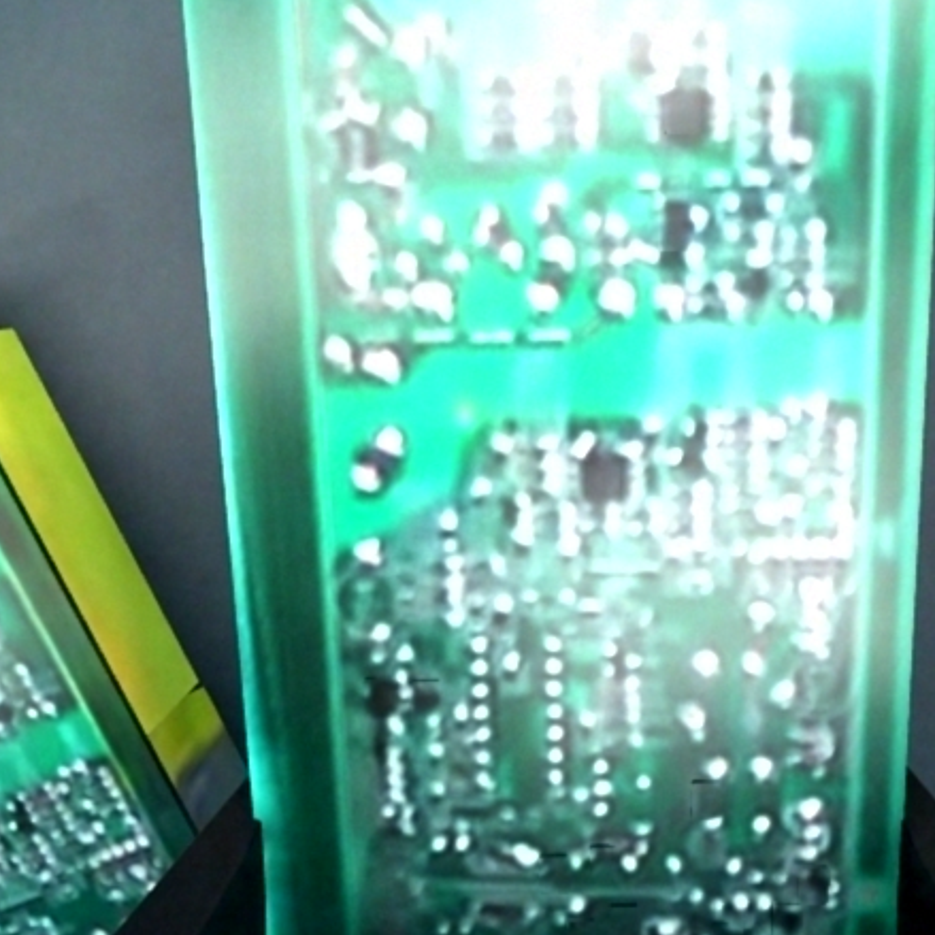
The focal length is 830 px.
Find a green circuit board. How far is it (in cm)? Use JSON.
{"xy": [693, 312], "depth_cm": 9.7}
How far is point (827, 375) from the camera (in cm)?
9.8
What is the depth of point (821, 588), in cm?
10.2
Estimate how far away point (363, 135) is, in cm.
9.3
